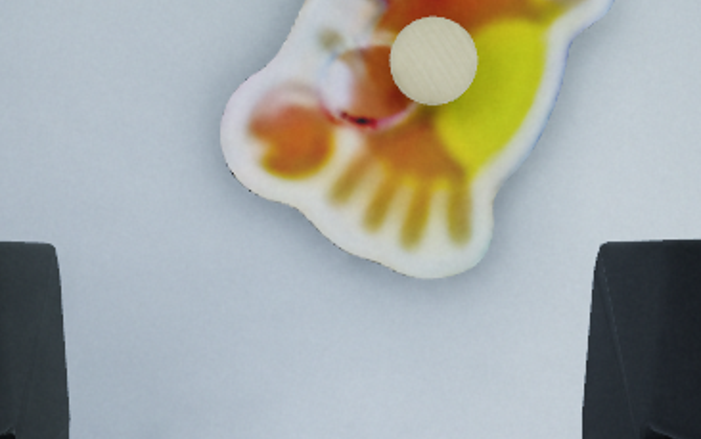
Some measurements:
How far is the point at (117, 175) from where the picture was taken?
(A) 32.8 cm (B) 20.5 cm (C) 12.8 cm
(B) 20.5 cm

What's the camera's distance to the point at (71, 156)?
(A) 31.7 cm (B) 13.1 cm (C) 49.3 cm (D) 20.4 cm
(D) 20.4 cm

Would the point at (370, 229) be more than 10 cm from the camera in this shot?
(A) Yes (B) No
(A) Yes

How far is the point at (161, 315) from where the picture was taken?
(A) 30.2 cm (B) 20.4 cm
(B) 20.4 cm

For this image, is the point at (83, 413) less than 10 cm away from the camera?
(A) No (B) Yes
(A) No

